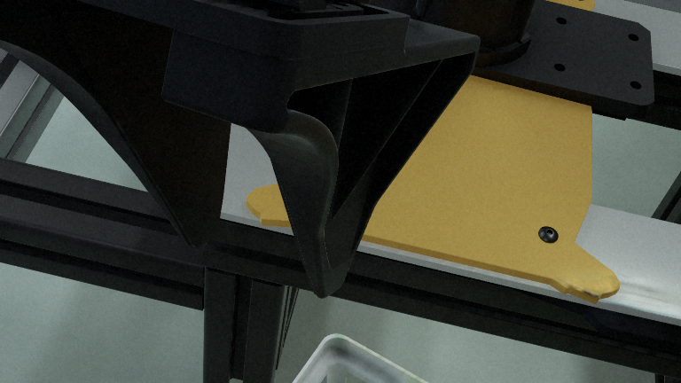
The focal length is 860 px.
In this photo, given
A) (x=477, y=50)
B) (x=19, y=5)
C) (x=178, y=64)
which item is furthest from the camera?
(x=477, y=50)

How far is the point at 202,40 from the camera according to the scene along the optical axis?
13.1 centimetres

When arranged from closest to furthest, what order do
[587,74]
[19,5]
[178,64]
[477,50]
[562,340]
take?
[178,64], [19,5], [477,50], [562,340], [587,74]

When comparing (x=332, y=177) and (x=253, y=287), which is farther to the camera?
(x=253, y=287)

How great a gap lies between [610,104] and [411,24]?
258mm

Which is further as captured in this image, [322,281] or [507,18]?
[507,18]

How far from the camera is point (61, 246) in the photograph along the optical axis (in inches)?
16.65

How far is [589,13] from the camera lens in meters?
0.48

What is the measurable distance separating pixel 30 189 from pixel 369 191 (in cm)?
25.9

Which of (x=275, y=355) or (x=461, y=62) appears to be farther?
(x=275, y=355)

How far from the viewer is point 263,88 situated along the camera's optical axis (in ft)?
0.42

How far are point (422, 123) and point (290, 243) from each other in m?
0.17

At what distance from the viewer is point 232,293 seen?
1.391 feet

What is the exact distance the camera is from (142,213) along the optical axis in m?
0.43

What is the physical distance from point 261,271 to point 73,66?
228 mm

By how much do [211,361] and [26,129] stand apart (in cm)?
16.7

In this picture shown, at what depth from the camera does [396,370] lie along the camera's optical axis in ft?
1.19

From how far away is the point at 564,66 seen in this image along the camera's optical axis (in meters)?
0.45

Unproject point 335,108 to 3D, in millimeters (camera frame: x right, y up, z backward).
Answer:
(-1, 16, -164)

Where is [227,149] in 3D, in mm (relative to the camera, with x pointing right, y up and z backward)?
(-33, 12, -253)

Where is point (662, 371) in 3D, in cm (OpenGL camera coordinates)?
(15.0, -8.4, -40.2)

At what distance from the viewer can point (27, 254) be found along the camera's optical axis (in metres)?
0.43

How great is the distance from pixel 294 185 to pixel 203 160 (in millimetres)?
63
